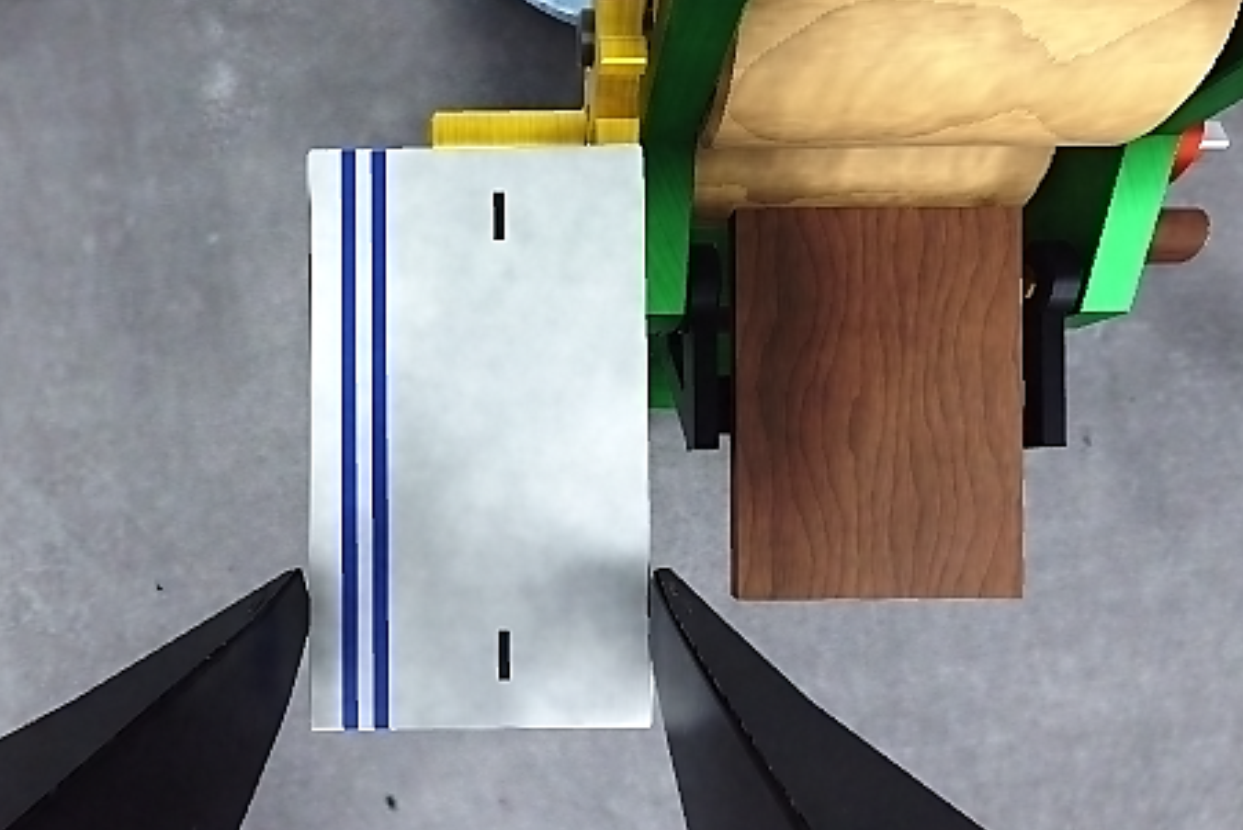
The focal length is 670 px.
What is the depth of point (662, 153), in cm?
14.4
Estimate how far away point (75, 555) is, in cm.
25.6
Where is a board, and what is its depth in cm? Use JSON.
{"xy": [847, 340], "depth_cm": 15.8}
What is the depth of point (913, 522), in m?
0.158
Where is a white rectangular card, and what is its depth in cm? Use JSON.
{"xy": [439, 409], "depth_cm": 10.9}
